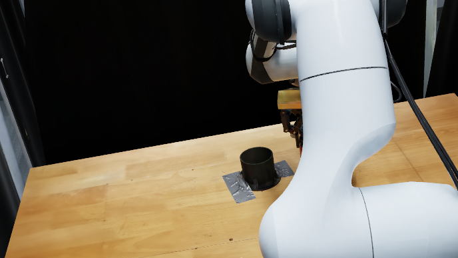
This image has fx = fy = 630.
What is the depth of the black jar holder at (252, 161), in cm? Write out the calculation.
Real span ~ 8.1 cm
Edge pixels: (242, 174), (274, 163)
Apparent span = sqrt((274 - 242)**2 + (174 - 163)**2) = 34 px
Depth = focal length * real span / apparent span = 630 * 8.1 / 34 = 150.1 cm
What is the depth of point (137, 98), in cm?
195.3
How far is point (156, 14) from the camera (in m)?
1.799
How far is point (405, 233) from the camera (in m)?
0.714
